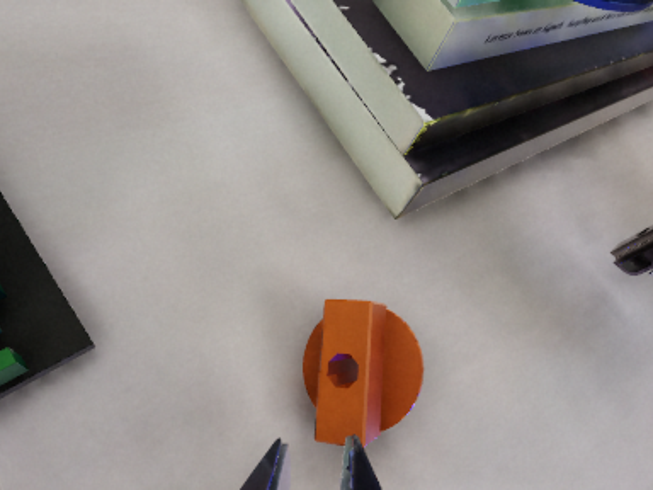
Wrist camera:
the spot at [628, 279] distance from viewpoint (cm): 21.6
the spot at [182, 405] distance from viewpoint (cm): 13.8
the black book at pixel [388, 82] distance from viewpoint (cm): 16.2
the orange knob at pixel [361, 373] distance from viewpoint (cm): 12.4
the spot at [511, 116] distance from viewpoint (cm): 20.0
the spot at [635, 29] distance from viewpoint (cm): 24.7
